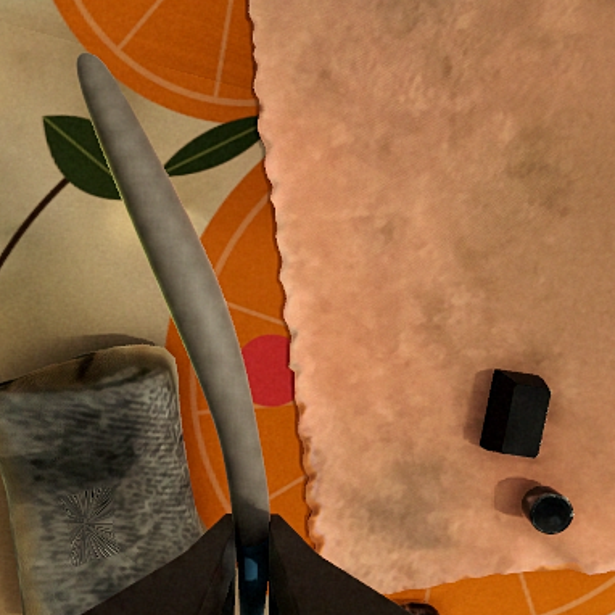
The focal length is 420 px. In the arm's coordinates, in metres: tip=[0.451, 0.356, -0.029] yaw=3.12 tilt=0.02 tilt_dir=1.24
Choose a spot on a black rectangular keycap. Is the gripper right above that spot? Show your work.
Black rectangular keycap: pixel (512, 421)
Where the gripper would land: (254, 428)
Offset right in the image ≈ 0.097 m
Offset up in the image ≈ 0.009 m
Image right, in the arm's axes = (cos(yaw), sin(yaw)) = (cos(3.12), sin(3.12)) = (-1.000, 0.022)
Image up, in the arm's axes = (-sin(yaw), cos(yaw)) = (-0.022, -1.000)
Move = offset right × image right + offset up × image up = 0.097 × (-1.000, 0.022) + 0.009 × (-0.022, -1.000) = (-0.097, -0.007) m
Target = tip + move = (0.451, 0.356) + (-0.097, -0.007) = (0.354, 0.349) m
Distance to move = √((-0.097)² + (-0.007)²) = 0.097 m
Lined up (within 0.02 m)? 0.097 ≥ 0.02, so no
